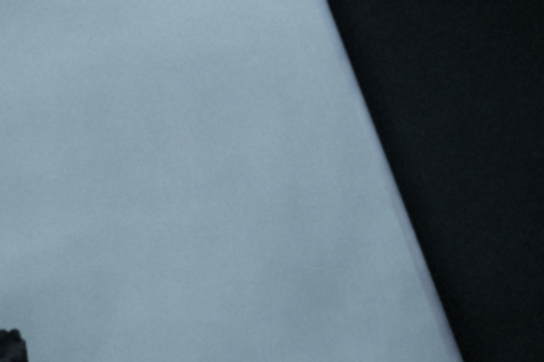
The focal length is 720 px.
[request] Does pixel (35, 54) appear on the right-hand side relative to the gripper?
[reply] No.
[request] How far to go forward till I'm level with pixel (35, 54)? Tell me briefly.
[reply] Looks like 9.4 centimetres.
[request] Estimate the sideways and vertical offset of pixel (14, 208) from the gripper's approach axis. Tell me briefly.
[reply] Go 5.9 centimetres to the left and 2.2 centimetres down.
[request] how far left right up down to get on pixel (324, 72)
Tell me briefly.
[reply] Approximately 0.8 centimetres to the right and 0.4 centimetres up.
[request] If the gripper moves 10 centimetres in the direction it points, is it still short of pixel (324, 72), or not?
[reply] No.
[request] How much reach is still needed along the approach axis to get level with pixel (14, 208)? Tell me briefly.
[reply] Roughly 6.8 centimetres ahead of the tips.
